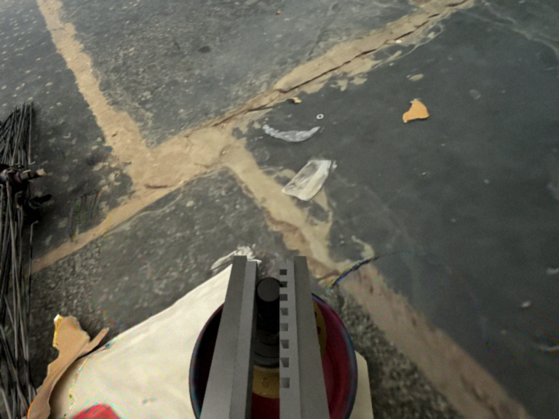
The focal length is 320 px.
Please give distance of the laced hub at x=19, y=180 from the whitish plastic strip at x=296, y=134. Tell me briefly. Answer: Around 31.7 cm.
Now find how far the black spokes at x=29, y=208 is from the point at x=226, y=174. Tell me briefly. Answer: 23.1 cm
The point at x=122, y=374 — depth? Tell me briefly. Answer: About 26.3 cm.
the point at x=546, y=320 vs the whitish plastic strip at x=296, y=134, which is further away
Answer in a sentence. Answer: The whitish plastic strip at x=296, y=134 is further.
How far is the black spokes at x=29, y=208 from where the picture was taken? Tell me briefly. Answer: 36.9 cm.
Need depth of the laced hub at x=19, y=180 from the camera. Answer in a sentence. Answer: The camera is 34.0 cm from the laced hub at x=19, y=180.
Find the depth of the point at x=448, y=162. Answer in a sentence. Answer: I'd estimate 36.0 cm.
